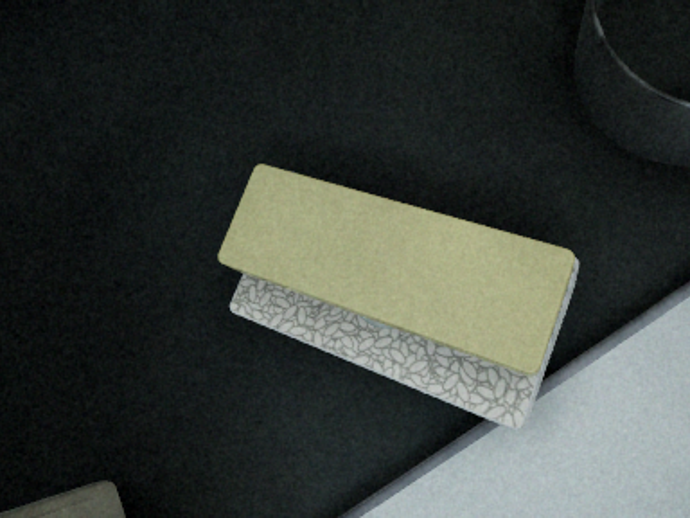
### i need the depth for the yellow-topped rectangular block at [304, 249]
12.7 centimeters

### Are the camera and the small dark biscuit cutter at [601, 81] separated by more than 7.7 centimeters? Reply YES or NO.
YES

### How far does point [685, 308] lie from the point of view of this shot?
13.1 centimeters

### How much distance separates the camera from point [311, 67]?
17.4 centimeters

### Is point [162, 349] at a shallower depth than point [665, 500]? Reply YES or NO.
NO

### Quick one: depth of point [105, 155]?
18.8 centimeters

### Can you tell how far point [358, 45] is from the camera?
17.2 centimeters

### I'm wondering how far the small dark biscuit cutter at [601, 81] is from the yellow-topped rectangular block at [304, 249].
7.6 centimeters

